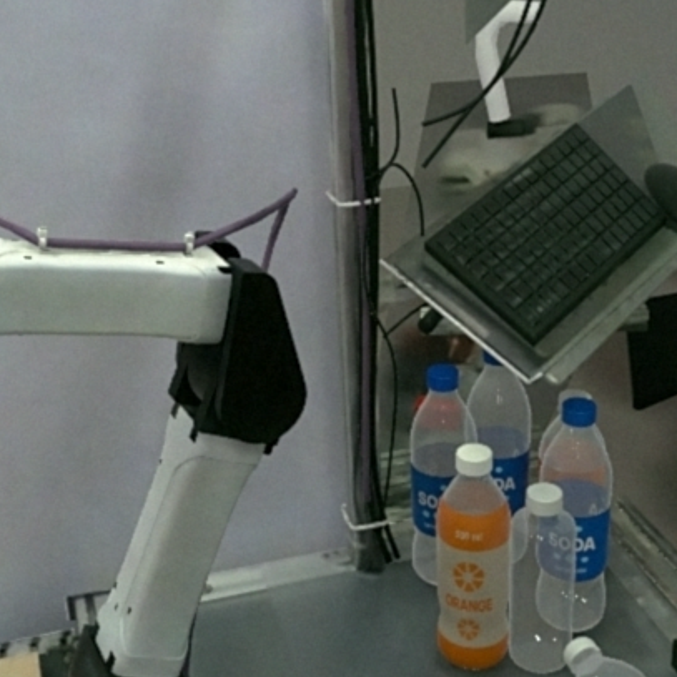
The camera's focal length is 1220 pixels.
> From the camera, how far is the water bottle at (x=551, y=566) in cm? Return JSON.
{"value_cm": 105.4}
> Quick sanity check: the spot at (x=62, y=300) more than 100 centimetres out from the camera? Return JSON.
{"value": false}
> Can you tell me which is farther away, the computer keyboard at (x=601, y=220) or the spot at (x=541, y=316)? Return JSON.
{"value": "computer keyboard at (x=601, y=220)"}
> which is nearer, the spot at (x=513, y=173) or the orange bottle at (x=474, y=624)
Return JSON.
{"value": "orange bottle at (x=474, y=624)"}
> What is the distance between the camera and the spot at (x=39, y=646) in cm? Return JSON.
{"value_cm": 119.6}
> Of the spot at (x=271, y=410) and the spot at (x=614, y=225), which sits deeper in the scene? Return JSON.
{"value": "spot at (x=614, y=225)"}
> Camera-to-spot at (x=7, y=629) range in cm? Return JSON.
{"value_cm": 122.3}
